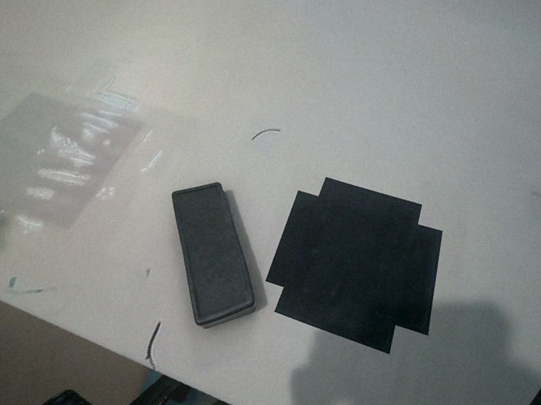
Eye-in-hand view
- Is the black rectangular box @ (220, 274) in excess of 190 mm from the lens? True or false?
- True
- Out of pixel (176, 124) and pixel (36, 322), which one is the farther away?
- Pixel (36, 322)
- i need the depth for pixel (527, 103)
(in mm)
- 401 mm
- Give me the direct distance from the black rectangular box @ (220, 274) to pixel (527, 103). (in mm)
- 416 mm
